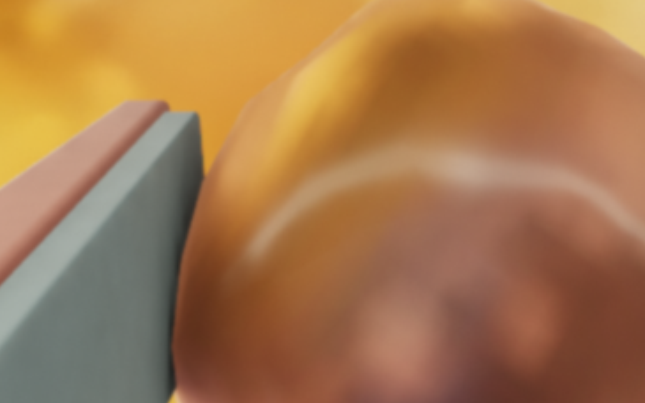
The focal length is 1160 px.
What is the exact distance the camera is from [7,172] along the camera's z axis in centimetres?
15.0

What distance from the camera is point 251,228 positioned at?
0.09 metres

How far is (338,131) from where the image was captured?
88 mm

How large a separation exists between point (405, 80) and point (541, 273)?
0.02 m

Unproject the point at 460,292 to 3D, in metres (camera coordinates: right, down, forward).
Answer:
(0.010, 0.007, 0.084)

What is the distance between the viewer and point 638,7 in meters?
0.15

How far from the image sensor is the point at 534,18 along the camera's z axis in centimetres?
9.3

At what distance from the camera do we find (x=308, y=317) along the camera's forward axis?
8.6 cm

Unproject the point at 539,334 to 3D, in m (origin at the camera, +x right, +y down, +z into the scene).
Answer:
(0.016, 0.010, 0.084)

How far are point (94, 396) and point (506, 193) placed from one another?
3.2 centimetres

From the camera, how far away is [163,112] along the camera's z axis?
0.10 m

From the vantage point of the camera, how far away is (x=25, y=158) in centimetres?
15.1

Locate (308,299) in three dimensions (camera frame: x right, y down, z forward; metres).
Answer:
(-0.001, 0.007, 0.086)

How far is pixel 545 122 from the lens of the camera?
3.41 inches
